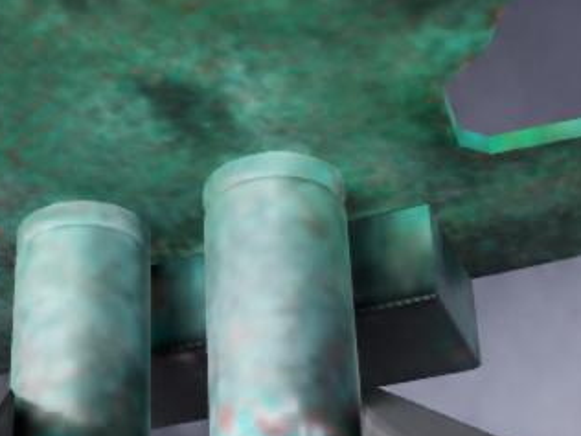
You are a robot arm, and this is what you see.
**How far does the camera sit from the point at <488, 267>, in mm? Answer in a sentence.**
The z-distance from the camera to the point at <488, 267> is 134 millimeters.

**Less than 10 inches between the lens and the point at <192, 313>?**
yes

